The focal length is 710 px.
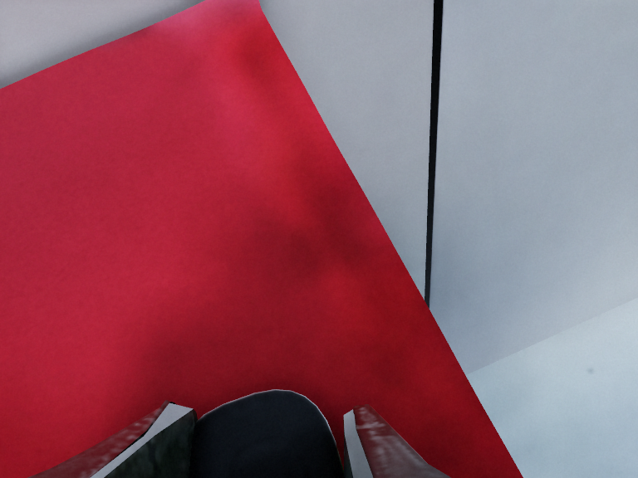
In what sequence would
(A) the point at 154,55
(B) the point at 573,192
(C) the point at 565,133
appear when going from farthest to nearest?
(B) the point at 573,192, (C) the point at 565,133, (A) the point at 154,55

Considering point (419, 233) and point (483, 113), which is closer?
point (483, 113)

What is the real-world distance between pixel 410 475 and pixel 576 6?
0.840 feet

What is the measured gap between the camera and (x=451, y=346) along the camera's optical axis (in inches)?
22.97

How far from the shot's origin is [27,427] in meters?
0.16

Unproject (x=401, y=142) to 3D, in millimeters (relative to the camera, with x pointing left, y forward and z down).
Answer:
(-36, 312, -43)

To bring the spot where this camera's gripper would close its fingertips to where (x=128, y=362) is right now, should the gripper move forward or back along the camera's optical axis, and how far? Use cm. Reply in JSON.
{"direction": "forward", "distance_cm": 4.4}

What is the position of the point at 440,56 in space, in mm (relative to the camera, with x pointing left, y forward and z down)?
(-47, 276, -71)

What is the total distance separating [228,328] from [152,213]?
1.52 inches

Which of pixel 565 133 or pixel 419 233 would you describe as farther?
pixel 419 233

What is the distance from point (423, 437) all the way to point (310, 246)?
51 millimetres

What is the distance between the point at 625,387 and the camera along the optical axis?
0.72m

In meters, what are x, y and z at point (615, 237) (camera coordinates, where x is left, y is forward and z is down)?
(-0.219, 0.524, -0.001)

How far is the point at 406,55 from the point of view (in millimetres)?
266

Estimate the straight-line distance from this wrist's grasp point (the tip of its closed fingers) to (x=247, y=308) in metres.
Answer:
0.05

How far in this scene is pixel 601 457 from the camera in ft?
2.27

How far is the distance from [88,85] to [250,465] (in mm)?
127

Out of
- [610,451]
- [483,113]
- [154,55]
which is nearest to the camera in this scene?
[154,55]

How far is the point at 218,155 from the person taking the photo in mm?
185

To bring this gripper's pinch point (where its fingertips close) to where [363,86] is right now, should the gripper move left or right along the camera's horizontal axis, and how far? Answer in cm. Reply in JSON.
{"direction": "right", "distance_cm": 2.6}

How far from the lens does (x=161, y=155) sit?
0.19 m

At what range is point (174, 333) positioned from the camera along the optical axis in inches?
6.39

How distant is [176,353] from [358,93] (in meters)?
0.15

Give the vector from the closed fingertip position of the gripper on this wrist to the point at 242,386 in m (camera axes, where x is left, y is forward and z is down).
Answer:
(0.007, 0.038, 0.006)

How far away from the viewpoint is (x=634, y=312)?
75.8cm

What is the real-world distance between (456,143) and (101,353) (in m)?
0.21

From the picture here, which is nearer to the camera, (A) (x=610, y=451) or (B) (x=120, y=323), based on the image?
(B) (x=120, y=323)
